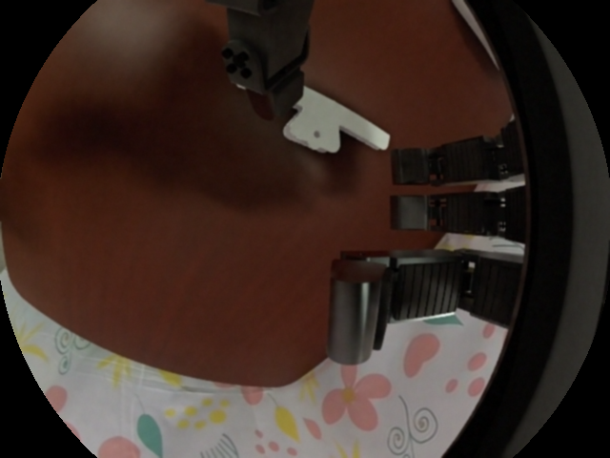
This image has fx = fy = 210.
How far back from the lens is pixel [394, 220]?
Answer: 13.2 centimeters from the camera.
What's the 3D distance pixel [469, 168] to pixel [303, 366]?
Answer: 41.8 centimeters
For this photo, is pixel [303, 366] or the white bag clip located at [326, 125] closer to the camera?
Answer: The white bag clip located at [326, 125] is the nearer one.
